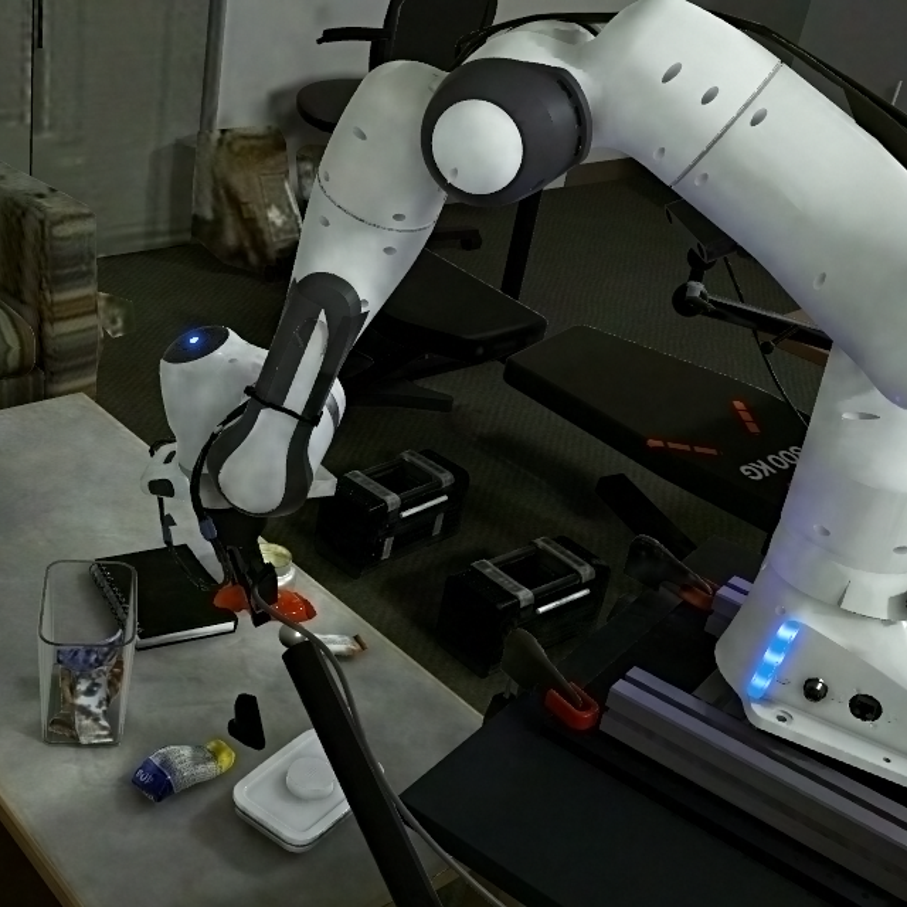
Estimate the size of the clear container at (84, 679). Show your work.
Physical span ≈ 21.2 cm
Edge pixels: (87, 560), (87, 747)
Span in the image = 747 - 560 = 187 px
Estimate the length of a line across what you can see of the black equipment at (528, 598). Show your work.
Physical span ≈ 35.4 cm
Edge pixels: (436, 639), (606, 564)
Span in the image = √((606 - 436)² + (639 - 564)²) = 186 px
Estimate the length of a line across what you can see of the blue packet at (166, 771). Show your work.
Physical span ≈ 11.3 cm
Edge pixels: (134, 786), (226, 744)
Span in the image = √((226 - 134)² + (786 - 744)²) = 101 px
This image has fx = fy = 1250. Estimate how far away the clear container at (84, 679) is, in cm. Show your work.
Depth = focal length · physical span / span in the image = 1250 · 21.2 / 187 = 141.7 cm
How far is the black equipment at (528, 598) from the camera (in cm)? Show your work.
Depth = focal length · physical span / span in the image = 1250 · 35.4 / 186 = 237.9 cm
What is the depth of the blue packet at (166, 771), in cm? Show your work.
Depth = focal length · physical span / span in the image = 1250 · 11.3 / 101 = 139.9 cm
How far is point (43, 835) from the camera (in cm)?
127.8
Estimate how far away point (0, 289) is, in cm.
257.9
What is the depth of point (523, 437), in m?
3.171
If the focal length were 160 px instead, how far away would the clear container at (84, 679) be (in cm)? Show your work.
Depth = focal length · physical span / span in the image = 160 · 21.2 / 187 = 18.1 cm
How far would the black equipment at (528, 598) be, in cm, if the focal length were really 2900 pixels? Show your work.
Depth = focal length · physical span / span in the image = 2900 · 35.4 / 186 = 551.9 cm
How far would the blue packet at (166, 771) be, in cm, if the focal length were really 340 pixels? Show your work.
Depth = focal length · physical span / span in the image = 340 · 11.3 / 101 = 38.0 cm
